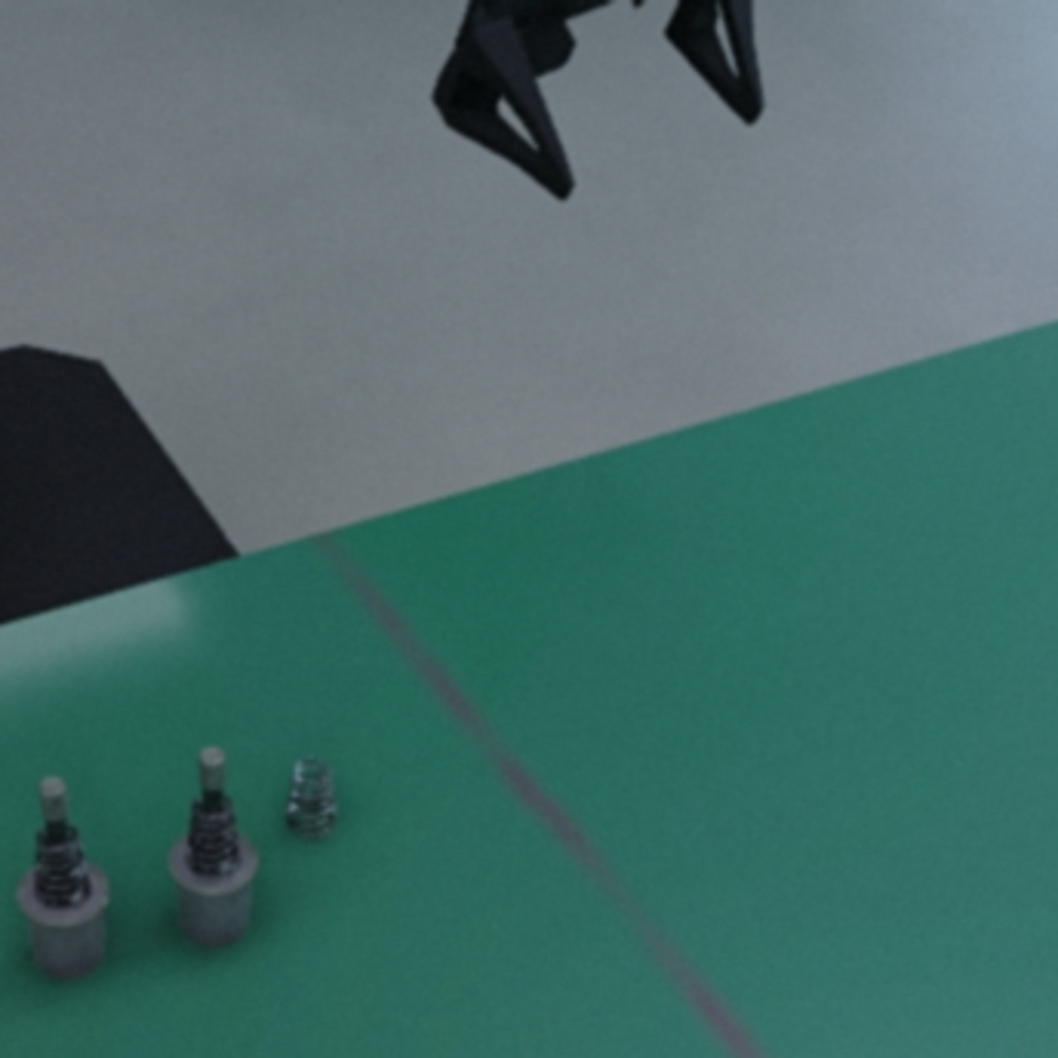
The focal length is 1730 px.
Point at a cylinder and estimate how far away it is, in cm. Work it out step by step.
Position in the image: (204, 908)
Edges: (175, 890), (252, 890)
Size in pixels = 252 − 175 = 77 px
Actual size ≈ 2.6 cm
Distance from the camera = focal length × actual size ÷ size in pixels = 1730 × 2.6 ÷ 77 = 58.4 cm
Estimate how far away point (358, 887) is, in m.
0.623
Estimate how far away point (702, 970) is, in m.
0.600
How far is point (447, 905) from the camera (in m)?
0.618
